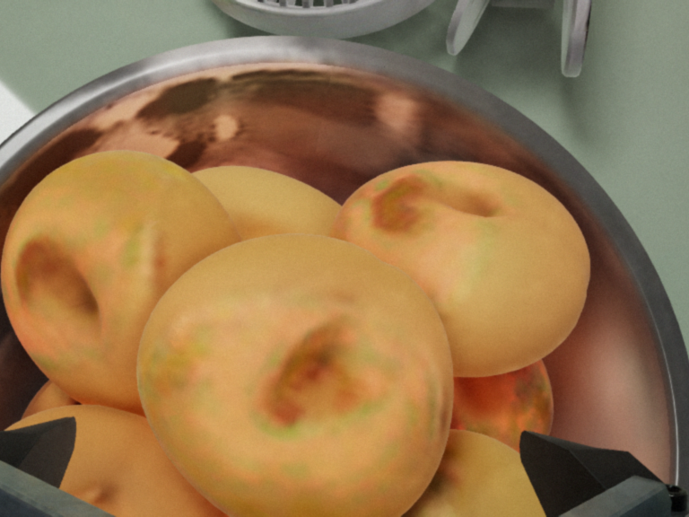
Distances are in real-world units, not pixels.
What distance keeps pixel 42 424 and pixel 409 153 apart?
212mm

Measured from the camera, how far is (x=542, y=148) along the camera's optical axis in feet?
1.094

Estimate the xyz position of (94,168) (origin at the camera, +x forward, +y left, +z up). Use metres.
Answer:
(0.293, 0.079, 0.029)

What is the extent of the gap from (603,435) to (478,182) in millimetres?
107

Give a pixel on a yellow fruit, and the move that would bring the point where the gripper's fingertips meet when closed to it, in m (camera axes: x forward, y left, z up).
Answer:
[266, 378], offset (0.015, 0.009, 0.008)

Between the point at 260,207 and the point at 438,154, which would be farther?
the point at 438,154

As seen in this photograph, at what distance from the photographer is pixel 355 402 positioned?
246 mm

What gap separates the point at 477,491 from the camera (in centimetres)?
27.6

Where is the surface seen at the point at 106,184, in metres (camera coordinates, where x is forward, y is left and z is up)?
(0.287, 0.074, 0.023)

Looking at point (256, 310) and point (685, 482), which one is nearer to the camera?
point (256, 310)

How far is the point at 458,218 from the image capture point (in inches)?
11.74

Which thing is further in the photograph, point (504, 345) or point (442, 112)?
point (442, 112)

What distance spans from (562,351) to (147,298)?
172 mm

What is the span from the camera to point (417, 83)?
0.336 metres

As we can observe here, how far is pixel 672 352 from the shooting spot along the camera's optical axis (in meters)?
0.318

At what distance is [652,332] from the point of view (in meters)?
0.320

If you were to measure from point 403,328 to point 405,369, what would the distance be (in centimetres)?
1.1

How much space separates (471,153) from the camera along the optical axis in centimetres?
35.2
